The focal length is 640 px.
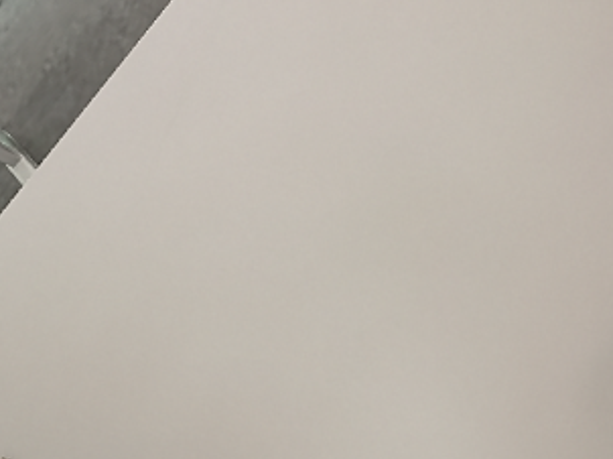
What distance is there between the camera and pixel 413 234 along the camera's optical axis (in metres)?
0.352

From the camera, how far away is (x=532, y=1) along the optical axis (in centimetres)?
38.1

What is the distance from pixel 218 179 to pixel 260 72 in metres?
0.099

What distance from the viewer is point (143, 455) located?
1.292ft

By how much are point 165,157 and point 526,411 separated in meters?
0.360

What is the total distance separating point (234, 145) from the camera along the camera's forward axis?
0.487 m

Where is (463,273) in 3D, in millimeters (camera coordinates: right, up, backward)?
(81, -23, -322)

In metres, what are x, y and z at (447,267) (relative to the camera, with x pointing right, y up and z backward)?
(0.075, -0.020, -0.330)

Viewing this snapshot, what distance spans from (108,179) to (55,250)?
0.071 m

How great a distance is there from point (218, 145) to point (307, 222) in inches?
5.11

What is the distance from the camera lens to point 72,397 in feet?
1.499

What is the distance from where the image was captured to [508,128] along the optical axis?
0.347 meters

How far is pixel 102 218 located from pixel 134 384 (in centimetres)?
16.7

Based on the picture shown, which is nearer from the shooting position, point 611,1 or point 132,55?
point 611,1

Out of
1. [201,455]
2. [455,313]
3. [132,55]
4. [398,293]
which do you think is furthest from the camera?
[132,55]

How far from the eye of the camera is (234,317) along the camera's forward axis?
403 mm

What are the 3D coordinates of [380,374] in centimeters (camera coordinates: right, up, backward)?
(3.8, -7.4, -32.4)

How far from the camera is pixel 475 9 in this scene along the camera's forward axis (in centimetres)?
40.6

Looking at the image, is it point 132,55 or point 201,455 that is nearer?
point 201,455

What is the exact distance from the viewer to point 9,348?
52.8 cm

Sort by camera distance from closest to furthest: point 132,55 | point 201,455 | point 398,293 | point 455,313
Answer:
point 455,313 → point 398,293 → point 201,455 → point 132,55

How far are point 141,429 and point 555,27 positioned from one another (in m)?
0.346
